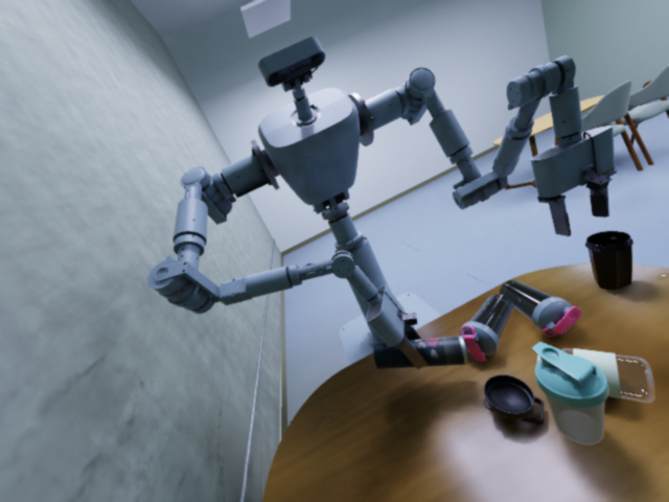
The black shaker lid seen at (514, 390) has a depth from the camera of 0.57 metres.
Of the pair the blue patterned flask seen at (447, 349) and the translucent shaker cup seen at (585, 418), the one farther out is the blue patterned flask.
The distance from the camera to the black shaker bottle seen at (619, 263) is 0.68 metres.
In terms of distance to the camera, between the smoky shaker seen at (517, 294) and the spot at pixel (536, 450) the larger belongs to the smoky shaker seen at (517, 294).
The distance between the camera and the spot at pixel (557, 357) comes out to 0.46 metres.
